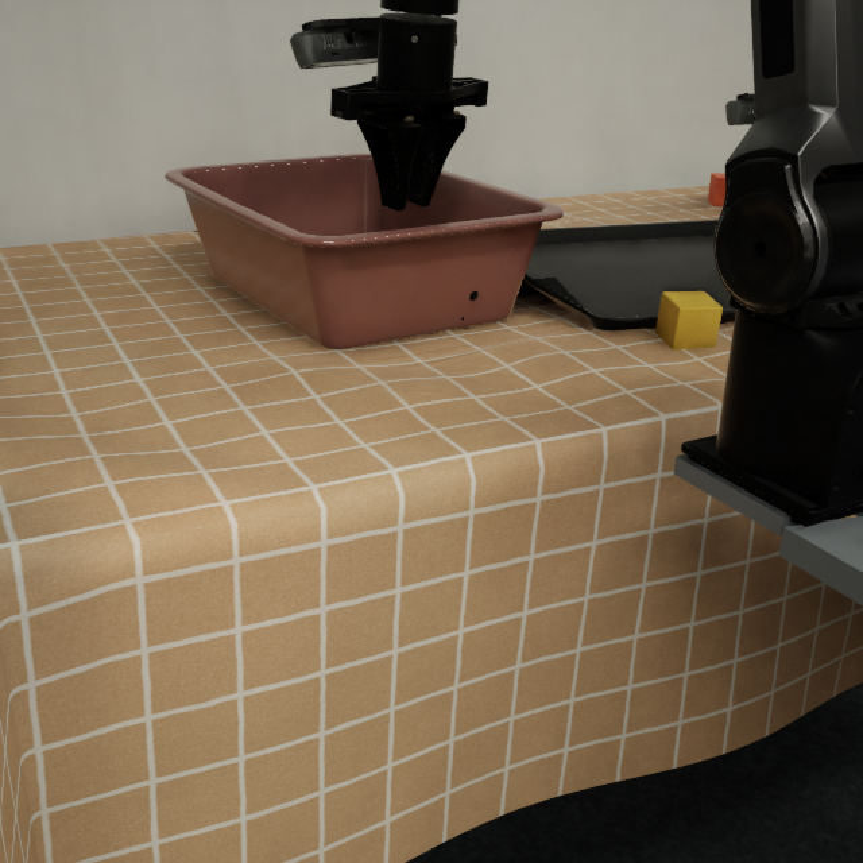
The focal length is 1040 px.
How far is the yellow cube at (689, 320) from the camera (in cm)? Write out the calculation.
Real size: about 4.7 cm
Opposite edges: (657, 320), (719, 320)
Size in pixels = 719 - 657 = 62 px
Distance = focal length * real size / size in pixels = 1040 * 4.7 / 62 = 78.8 cm
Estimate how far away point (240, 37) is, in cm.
102.6
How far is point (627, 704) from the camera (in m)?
0.722
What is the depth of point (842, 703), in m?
1.585
